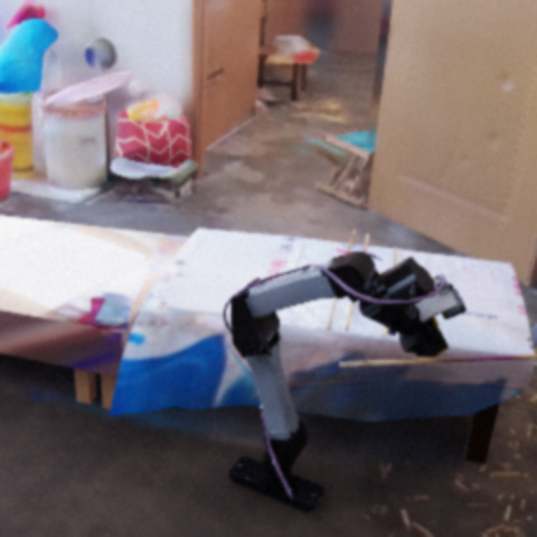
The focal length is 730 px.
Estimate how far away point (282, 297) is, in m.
1.352
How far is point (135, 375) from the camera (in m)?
1.617
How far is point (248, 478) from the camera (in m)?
1.577
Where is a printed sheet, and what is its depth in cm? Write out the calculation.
Position in the image: (200, 362)
Endpoints: (179, 309), (179, 406)
Span in pixels = 406 − 309 = 97 px
True span ≈ 21.8 cm
Distance from the camera = focal length × true span ÷ span in pixels = 730 × 21.8 ÷ 97 = 164.1 cm
